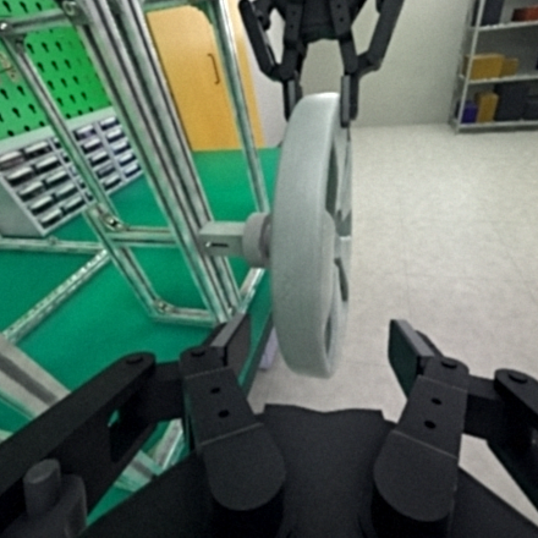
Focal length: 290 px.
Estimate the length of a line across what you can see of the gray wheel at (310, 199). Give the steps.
Physical span ≈ 22.6 cm
Endpoints: (310, 95), (310, 377)
Span in pixels = 377 - 95 = 282 px
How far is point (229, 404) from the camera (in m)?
0.066
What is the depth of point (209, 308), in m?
0.408
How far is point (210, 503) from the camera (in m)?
0.044
